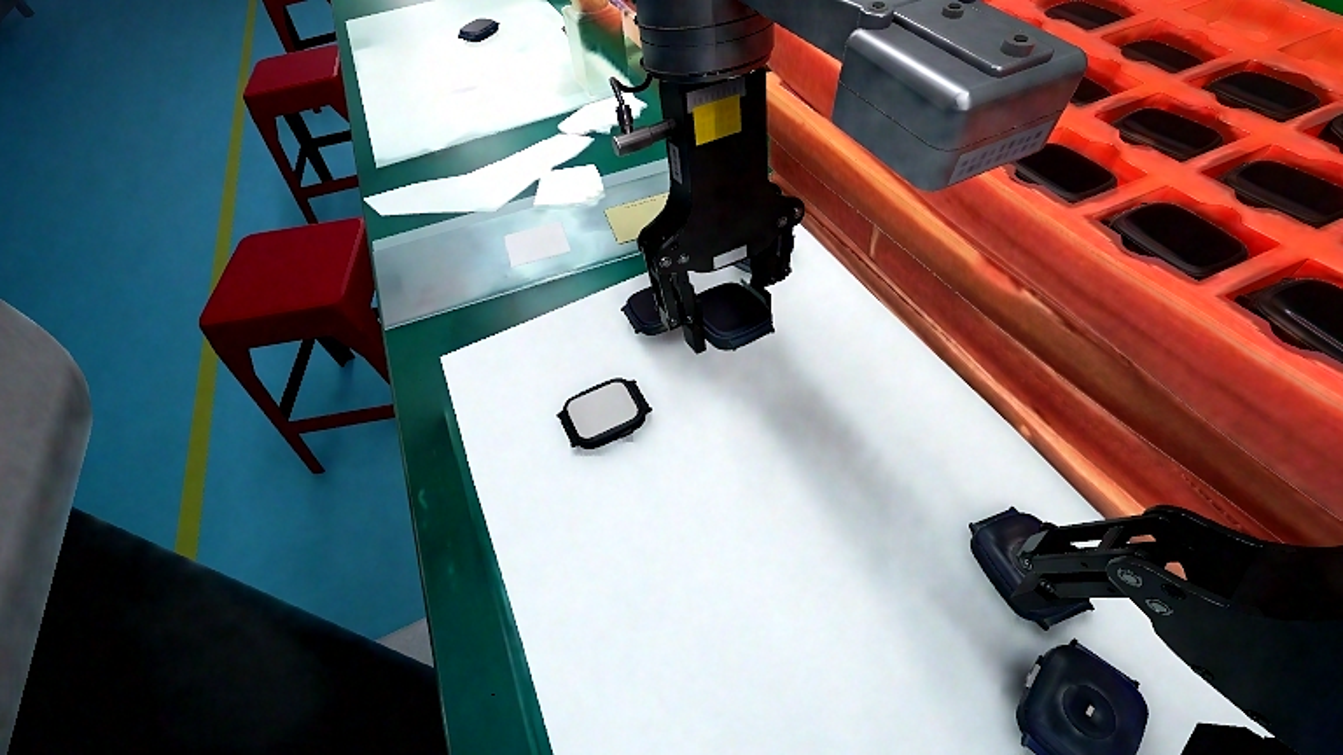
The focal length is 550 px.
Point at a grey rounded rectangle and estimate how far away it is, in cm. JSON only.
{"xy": [598, 404], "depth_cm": 36.4}
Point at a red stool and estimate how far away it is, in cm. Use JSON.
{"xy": [312, 271], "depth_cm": 98.1}
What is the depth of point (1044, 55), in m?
0.125
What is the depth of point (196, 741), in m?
0.181
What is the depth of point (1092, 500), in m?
0.310
